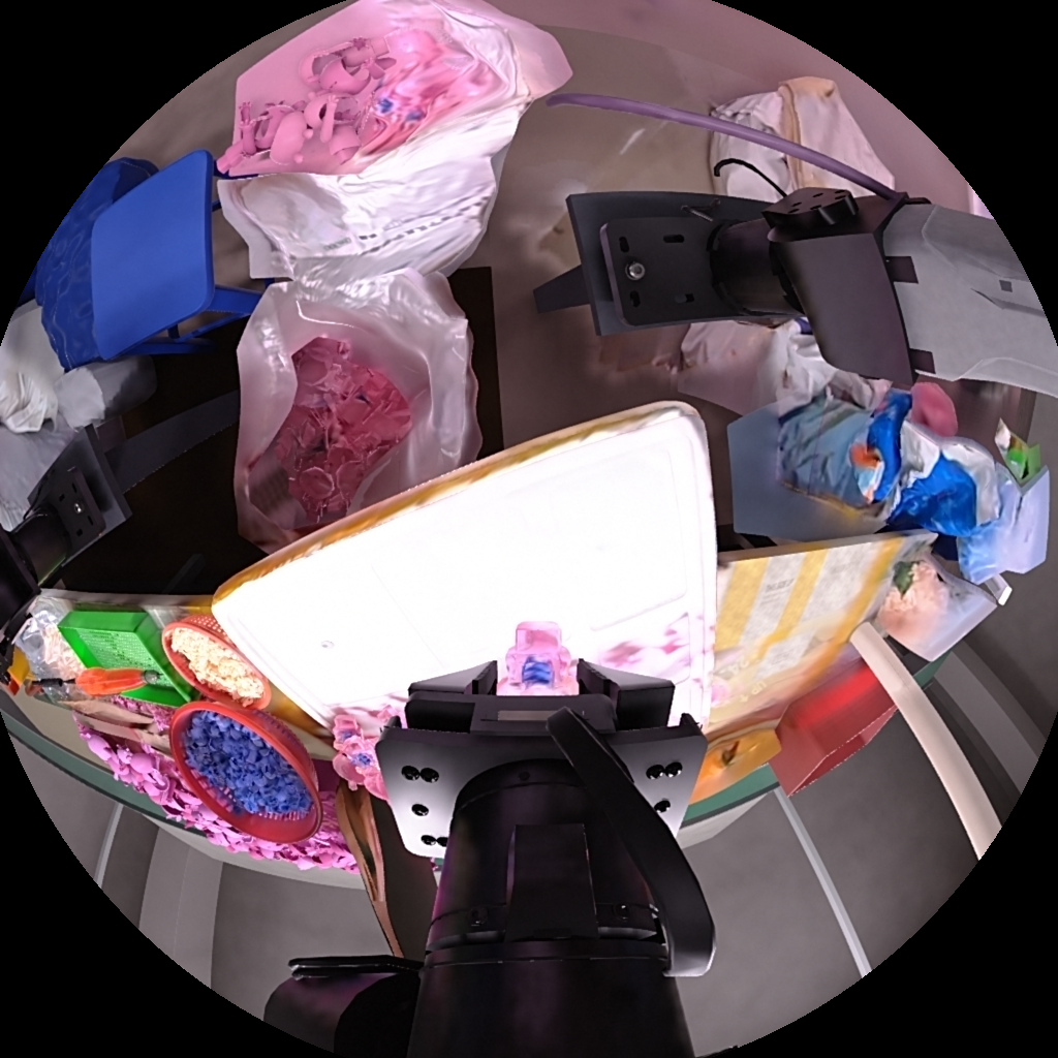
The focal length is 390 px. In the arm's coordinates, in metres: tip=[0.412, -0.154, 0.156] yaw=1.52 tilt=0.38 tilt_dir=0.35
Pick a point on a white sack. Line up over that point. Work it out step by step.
White sack: at (372, 185)
Spot straight below the gripper: (513, 565)
Error right in the picture ≈ -0.104 m
Error up in the picture ≈ 0.310 m
Picture right, in the arm's axes = (cos(yaw), sin(yaw)) = (cos(1.52), sin(1.52)) = (0.051, 0.999)
Picture up, in the arm's axes = (-sin(yaw), cos(yaw)) = (-0.999, 0.051)
Move = error right × picture right + error up × picture up = -0.104 × (0.051, 0.999) + 0.310 × (-0.999, 0.051) = (-0.315, -0.088) m
Goal = tip + move = (0.412, -0.154) + (-0.315, -0.088) = (0.097, -0.242) m
Distance to move = √((-0.315)² + (-0.088)²) = 0.327 m
Lined up to begin with (within 0.02 m)? 0.327 ≥ 0.02, so no
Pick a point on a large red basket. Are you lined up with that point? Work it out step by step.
Large red basket: at (304, 832)
Spot straight below the gripper: (513, 565)
Error right in the picture ≈ -0.297 m
Error up in the picture ≈ -0.336 m
Picture right, in the arm's axes = (cos(yaw), sin(yaw)) = (cos(1.52), sin(1.52)) = (0.051, 0.999)
Picture up, in the arm's axes = (-sin(yaw), cos(yaw)) = (-0.999, 0.051)
Move = error right × picture right + error up × picture up = -0.297 × (0.051, 0.999) + (-0.336) × (-0.999, 0.051) = (0.321, -0.314) m
Goal = tip + move = (0.412, -0.154) + (0.321, -0.314) = (0.733, -0.468) m
Distance to move = √(0.321² + (-0.314)²) = 0.449 m
Lined up (within 0.02 m)? 0.449 ≥ 0.02, so no
